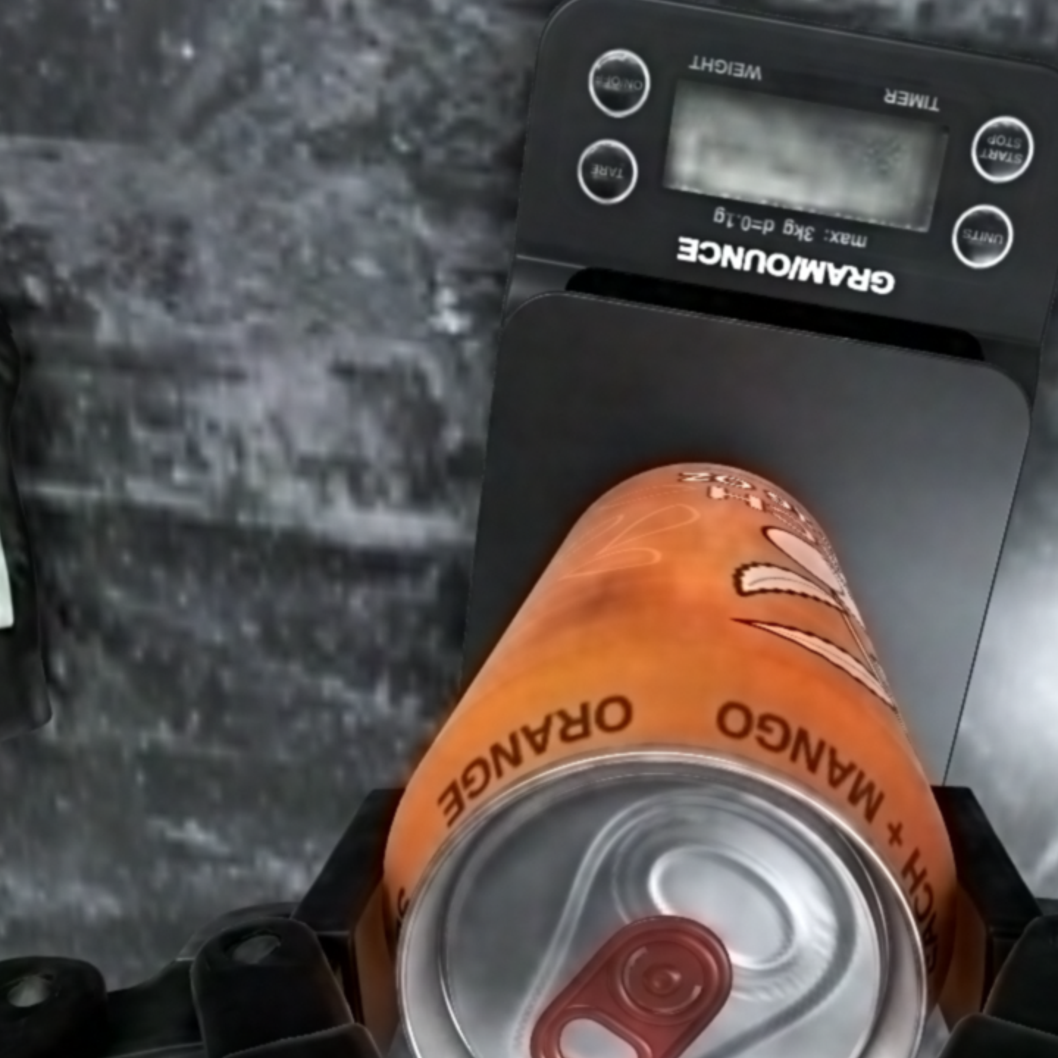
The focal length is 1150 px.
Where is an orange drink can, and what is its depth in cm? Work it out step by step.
Location: (589, 829)
Edge pixels: (397, 810), (938, 810)
Size in the image = 938 - 397 = 541 px
Actual size: about 5.8 cm
Depth = focal length * actual size / size in the image = 1150 * 5.8 / 541 = 12.3 cm
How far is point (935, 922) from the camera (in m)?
0.12
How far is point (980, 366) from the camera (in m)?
0.27
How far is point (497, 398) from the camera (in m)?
0.27
